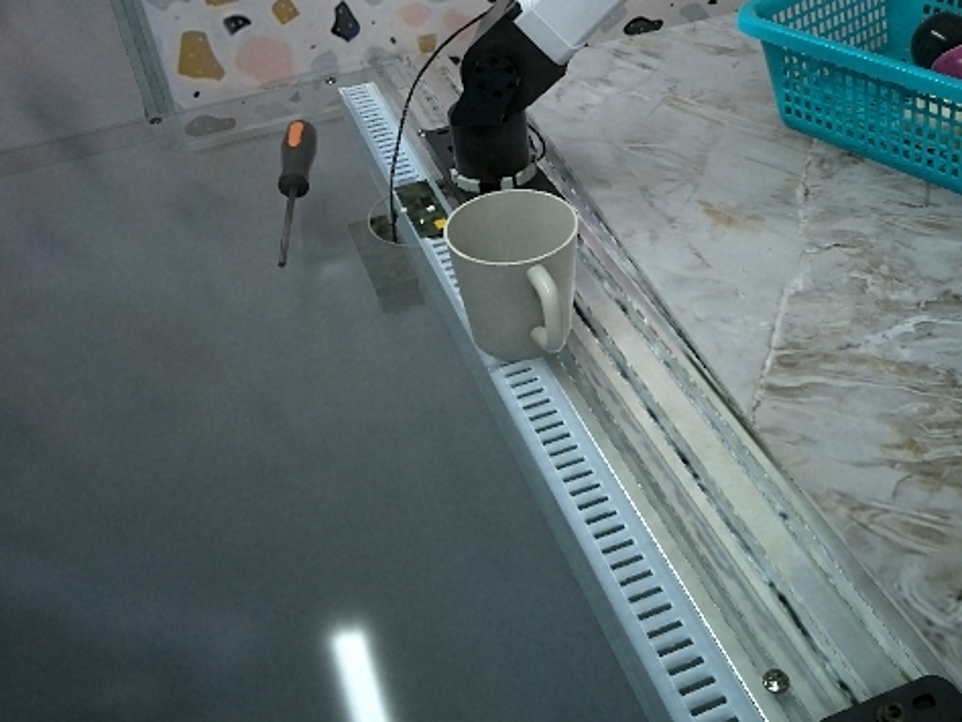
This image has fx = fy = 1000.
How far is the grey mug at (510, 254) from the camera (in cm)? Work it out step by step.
True size ~ 11.4 cm
Edge pixels: (510, 189), (510, 359)
Apparent size = 359 - 189 = 170 px
Depth = focal length * true size / apparent size = 1000 * 11.4 / 170 = 67.1 cm
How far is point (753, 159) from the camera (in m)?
0.853
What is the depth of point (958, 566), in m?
0.512
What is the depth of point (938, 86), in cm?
71.4
